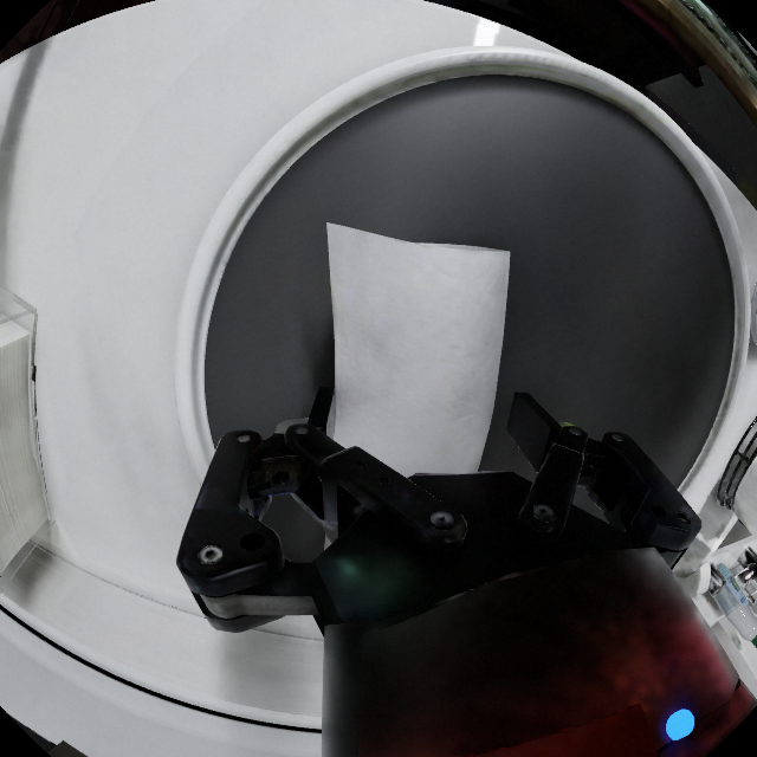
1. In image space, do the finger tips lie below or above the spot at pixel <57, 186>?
below
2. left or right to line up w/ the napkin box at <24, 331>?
left
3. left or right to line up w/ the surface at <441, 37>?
right
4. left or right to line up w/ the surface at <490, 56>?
right
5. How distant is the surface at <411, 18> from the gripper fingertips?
~227mm
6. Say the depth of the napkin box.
~161mm
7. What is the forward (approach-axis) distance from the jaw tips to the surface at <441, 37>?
~40mm
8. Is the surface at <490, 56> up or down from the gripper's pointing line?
up
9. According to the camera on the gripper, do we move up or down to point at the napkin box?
up
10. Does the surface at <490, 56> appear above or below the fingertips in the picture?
above
